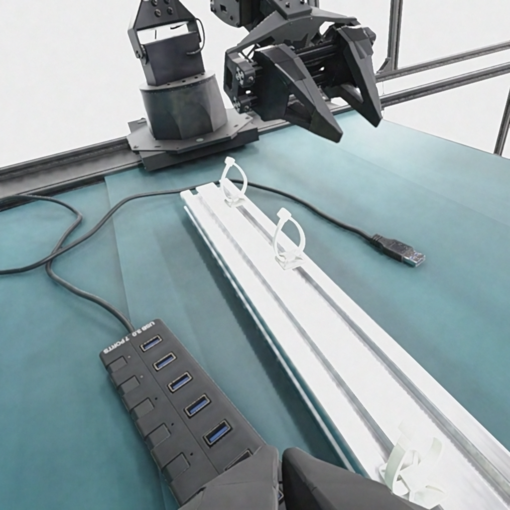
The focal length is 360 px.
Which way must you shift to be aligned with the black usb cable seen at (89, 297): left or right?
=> Left
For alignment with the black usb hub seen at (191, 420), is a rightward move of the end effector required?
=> No
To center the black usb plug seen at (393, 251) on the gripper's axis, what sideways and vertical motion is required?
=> Right: 0.113 m, up: 0.027 m
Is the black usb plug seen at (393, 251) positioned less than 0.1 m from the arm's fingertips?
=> No
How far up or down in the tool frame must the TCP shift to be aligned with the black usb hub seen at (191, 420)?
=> Down: 0.056 m
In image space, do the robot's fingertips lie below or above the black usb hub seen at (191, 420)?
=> Below
